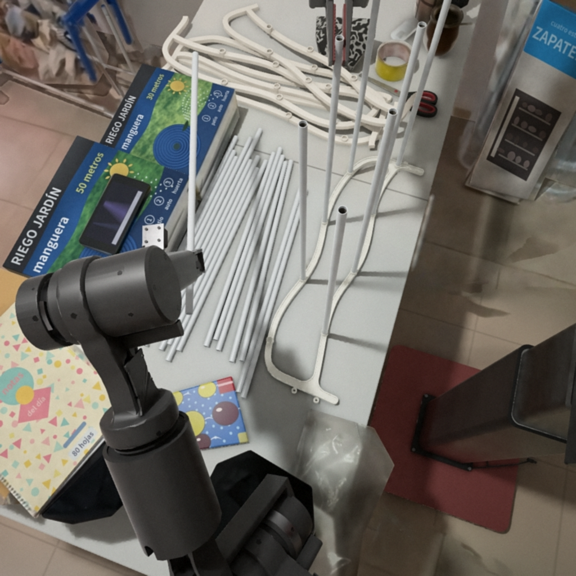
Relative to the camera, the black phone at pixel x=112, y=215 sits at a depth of 958mm.
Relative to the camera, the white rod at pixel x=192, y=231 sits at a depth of 737mm.
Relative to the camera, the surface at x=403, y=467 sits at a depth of 1532mm.
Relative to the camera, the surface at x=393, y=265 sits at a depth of 1044mm.
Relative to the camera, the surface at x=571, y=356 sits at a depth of 685mm.
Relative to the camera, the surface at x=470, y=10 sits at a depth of 1310mm.
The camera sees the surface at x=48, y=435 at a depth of 780mm.
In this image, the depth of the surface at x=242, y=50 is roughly 1281mm.
